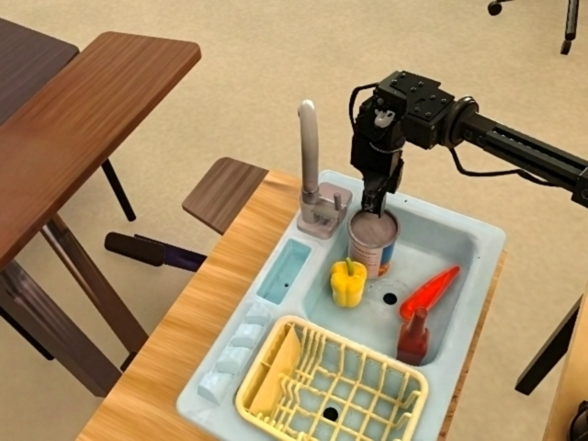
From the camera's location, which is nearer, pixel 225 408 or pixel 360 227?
pixel 225 408

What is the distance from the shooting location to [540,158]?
440 mm

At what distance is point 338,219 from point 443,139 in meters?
0.205

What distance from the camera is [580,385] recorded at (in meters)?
0.682

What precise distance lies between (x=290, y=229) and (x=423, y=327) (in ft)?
0.716

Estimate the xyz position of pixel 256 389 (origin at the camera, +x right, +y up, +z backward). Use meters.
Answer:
(-0.042, -0.191, -0.605)

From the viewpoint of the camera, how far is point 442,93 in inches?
19.79

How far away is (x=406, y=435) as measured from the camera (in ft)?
1.765

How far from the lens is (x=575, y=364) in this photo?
69.9cm

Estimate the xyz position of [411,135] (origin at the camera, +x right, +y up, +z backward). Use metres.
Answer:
(0.110, 0.080, -0.503)

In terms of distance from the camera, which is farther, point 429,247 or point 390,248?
point 429,247

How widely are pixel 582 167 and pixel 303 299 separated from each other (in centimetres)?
34.1

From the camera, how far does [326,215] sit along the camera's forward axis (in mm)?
670

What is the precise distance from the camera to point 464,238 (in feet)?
2.301

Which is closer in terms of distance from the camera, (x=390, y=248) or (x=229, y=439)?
(x=229, y=439)

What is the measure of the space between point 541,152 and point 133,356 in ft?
1.864

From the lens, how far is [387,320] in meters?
0.689
